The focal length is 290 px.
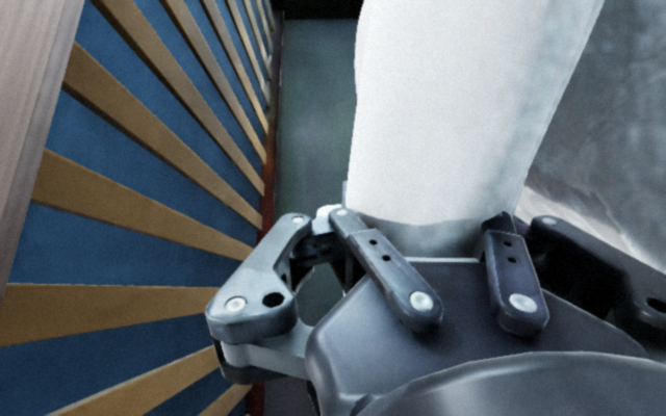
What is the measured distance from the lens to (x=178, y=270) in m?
0.636

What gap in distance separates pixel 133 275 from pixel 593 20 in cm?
62.8

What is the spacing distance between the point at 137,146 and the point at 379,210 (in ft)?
1.822

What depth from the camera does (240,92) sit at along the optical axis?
1035 mm

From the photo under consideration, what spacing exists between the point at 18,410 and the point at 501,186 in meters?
0.531

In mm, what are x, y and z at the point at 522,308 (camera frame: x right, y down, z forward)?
(47, 25, 70)

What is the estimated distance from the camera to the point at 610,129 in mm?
291

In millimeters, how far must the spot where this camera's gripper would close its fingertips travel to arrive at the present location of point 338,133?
1359

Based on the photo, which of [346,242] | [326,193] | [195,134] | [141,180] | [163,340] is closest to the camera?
[346,242]

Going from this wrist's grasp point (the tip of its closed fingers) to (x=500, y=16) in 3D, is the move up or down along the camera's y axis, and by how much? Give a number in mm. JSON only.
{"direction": "up", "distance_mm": 51}

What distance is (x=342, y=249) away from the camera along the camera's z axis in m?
0.125

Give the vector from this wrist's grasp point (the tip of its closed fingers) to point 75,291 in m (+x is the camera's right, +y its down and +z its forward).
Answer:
(-0.375, 0.118, 0.204)

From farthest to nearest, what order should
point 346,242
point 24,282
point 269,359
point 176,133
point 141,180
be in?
point 176,133 → point 141,180 → point 24,282 → point 346,242 → point 269,359

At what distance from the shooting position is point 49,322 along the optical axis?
340 mm

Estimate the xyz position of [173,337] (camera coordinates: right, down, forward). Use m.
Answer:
(-0.344, 0.279, 0.616)

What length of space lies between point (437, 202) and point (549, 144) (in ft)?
1.233

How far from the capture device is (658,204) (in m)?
0.263

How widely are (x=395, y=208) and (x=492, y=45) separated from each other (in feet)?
0.206

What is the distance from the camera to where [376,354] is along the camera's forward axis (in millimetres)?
67

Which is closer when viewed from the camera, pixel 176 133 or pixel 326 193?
pixel 176 133

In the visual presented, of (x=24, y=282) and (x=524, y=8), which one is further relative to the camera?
(x=24, y=282)

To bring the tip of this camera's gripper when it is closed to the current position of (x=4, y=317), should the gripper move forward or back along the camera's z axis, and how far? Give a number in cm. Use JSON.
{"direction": "forward", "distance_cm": 12.5}

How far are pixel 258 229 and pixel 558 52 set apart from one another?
121.6cm

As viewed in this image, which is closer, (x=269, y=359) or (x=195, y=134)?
(x=269, y=359)

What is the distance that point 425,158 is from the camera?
107mm

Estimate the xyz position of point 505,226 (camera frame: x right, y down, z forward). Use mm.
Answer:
(67, 7, 112)

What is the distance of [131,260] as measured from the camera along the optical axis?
1.632 ft
